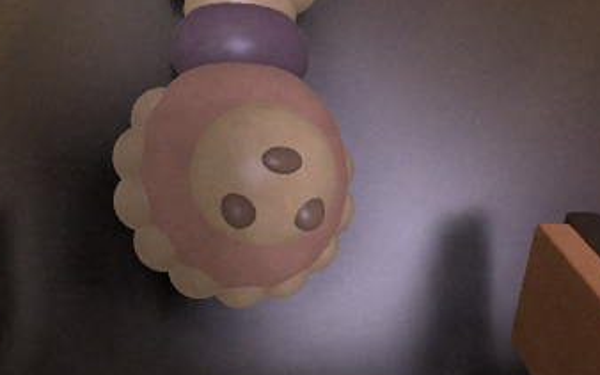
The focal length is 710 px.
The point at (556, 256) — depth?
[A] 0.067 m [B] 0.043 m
[A] 0.067 m
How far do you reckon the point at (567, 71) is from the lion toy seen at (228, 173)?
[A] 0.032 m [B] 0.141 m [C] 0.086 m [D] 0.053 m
[D] 0.053 m
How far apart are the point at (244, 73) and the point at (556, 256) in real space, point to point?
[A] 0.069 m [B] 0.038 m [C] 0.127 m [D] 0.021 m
[B] 0.038 m
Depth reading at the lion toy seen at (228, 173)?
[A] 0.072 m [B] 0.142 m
[A] 0.072 m
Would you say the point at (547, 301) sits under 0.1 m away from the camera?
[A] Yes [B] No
[A] Yes
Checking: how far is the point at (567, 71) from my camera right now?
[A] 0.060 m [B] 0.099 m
[B] 0.099 m
